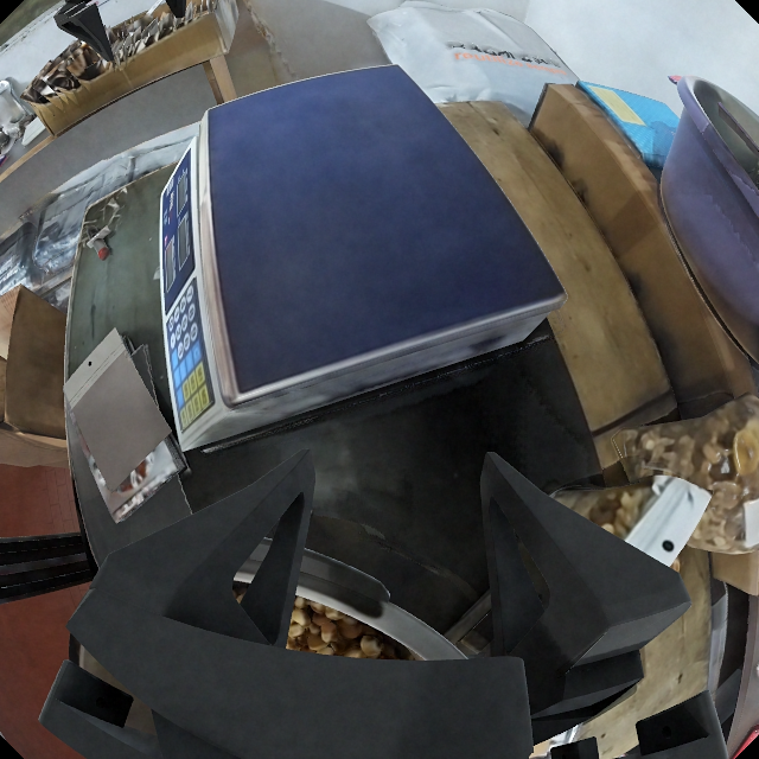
Q: distance gripper fingertips→the weighing scale @ (421,247)?
A: around 6.1 in
Q: Where does the spot at (655,331) sit, left or right, with respect to the gripper?
A: right
Q: Identify the one nearer the gripper fingertips: the spot at (746,428) or the spot at (667,171).
A: the spot at (746,428)
Q: With 4 in more along my pointing direction, would I still be short of the spot at (655,331)? Answer yes or no.
A: yes
